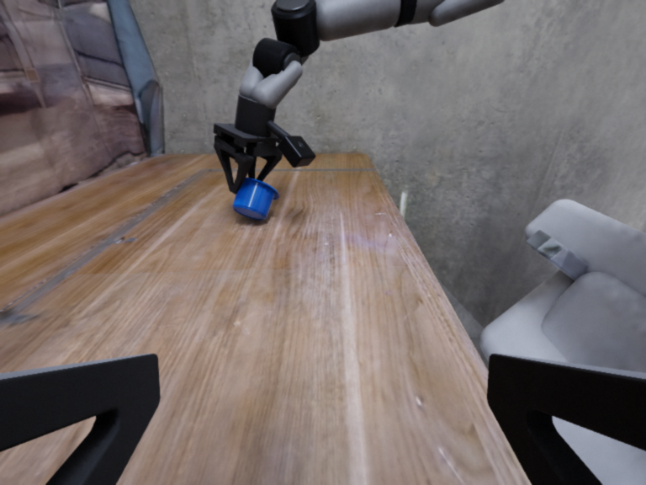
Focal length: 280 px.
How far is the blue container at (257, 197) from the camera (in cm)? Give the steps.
Actual size: about 5.7 cm
Opposite edges: (238, 190), (269, 208)
Size in the image = sqrt((269 - 238)^2 + (208 - 190)^2) = 36 px
Depth = focal length * actual size / size in the image = 280 * 5.7 / 36 = 44.3 cm
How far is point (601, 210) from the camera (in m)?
1.055
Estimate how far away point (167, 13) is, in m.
0.835
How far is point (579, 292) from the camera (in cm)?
43.2
